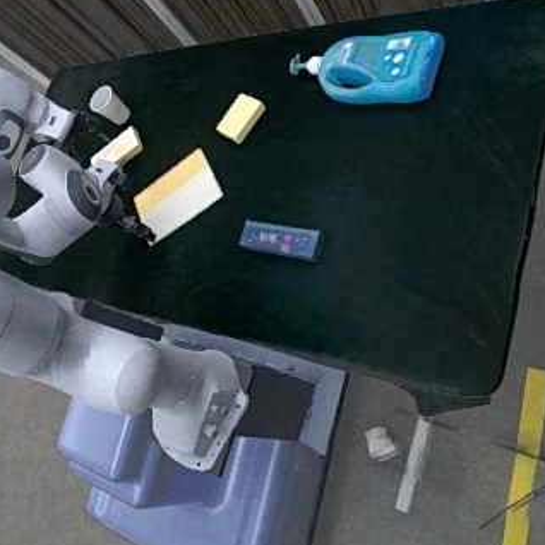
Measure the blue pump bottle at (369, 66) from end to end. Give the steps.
Actual span ≈ 22.6 cm
Opposite edges: (318, 66), (438, 66)
Apparent span = 438 - 318 = 120 px
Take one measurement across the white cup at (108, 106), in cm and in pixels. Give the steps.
Actual span ≈ 10.7 cm
Opposite edges: (94, 92), (123, 121)
Apparent span = √((123 - 94)² + (121 - 92)²) = 41 px
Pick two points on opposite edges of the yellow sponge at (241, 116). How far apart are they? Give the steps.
Actual span ≈ 10.2 cm
Opposite edges: (227, 136), (254, 99)
Apparent span = √((254 - 227)² + (136 - 99)²) = 46 px
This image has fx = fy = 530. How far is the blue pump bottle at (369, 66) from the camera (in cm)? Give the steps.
Depth = focal length × actual span / apparent span = 530 × 22.6 / 120 = 99.8 cm
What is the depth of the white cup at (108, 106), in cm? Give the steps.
Depth = focal length × actual span / apparent span = 530 × 10.7 / 41 = 138.3 cm
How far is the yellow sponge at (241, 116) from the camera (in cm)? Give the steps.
Depth = focal length × actual span / apparent span = 530 × 10.2 / 46 = 117.5 cm
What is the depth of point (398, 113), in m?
1.005
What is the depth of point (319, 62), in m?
1.088
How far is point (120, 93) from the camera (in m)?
1.498
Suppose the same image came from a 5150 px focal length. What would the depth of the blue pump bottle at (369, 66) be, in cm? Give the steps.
Depth = focal length × actual span / apparent span = 5150 × 22.6 / 120 = 969.9 cm
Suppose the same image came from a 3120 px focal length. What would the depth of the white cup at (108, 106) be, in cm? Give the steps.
Depth = focal length × actual span / apparent span = 3120 × 10.7 / 41 = 814.2 cm
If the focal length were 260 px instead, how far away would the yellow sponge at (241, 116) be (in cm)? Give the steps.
Depth = focal length × actual span / apparent span = 260 × 10.2 / 46 = 57.7 cm
